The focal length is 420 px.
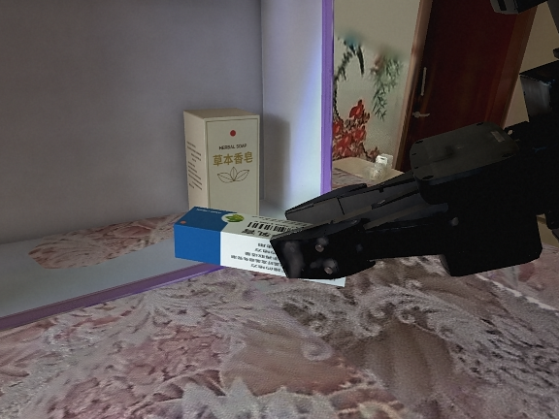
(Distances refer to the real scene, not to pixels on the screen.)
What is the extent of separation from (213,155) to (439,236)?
212 mm

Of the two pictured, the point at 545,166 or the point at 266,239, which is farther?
the point at 266,239

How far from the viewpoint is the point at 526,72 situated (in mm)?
214

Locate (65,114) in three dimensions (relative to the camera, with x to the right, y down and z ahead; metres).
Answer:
(-0.174, -0.077, 0.344)

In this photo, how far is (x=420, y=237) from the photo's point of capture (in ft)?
0.650

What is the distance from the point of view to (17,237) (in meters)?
0.351

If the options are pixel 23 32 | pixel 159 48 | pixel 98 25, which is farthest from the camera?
pixel 159 48

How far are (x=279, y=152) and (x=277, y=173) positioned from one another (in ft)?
0.075

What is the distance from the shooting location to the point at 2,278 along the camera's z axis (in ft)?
0.989

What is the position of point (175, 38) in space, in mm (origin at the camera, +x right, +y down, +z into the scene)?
(-92, -151, 370)

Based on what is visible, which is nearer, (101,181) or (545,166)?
(545,166)

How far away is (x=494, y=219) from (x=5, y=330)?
28.2 centimetres

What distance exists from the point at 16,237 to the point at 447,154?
1.104 ft

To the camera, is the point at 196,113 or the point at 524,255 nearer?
the point at 524,255

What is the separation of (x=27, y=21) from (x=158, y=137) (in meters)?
0.128

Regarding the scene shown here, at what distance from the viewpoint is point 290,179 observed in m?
0.412

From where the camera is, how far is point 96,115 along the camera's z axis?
1.166ft

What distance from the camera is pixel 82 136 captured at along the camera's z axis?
0.354m

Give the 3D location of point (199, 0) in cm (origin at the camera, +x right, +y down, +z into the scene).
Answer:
(-7.1, -18.5, 37.2)

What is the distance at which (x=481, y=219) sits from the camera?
20.2cm

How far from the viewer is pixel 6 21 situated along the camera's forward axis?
308 mm

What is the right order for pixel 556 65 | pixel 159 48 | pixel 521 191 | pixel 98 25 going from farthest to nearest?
pixel 159 48 > pixel 98 25 > pixel 556 65 > pixel 521 191

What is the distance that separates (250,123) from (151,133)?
95 mm
